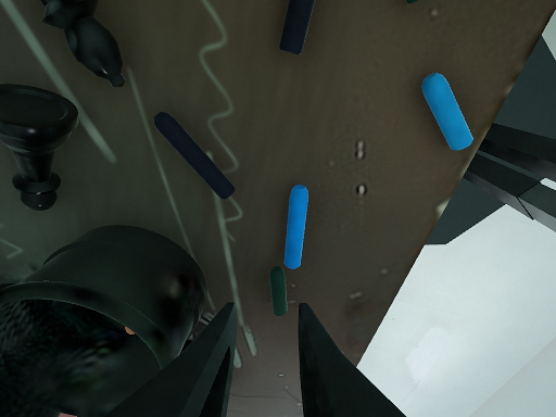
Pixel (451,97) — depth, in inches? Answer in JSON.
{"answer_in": 3.2}
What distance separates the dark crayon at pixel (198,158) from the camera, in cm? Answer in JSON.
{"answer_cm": 9.0}
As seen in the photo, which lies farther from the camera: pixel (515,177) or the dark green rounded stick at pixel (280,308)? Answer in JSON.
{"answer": "pixel (515,177)"}
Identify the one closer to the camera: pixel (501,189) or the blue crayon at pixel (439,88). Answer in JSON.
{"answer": "blue crayon at pixel (439,88)"}
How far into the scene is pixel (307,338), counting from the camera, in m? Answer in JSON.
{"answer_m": 0.078}
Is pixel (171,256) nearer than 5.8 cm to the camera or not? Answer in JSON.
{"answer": false}
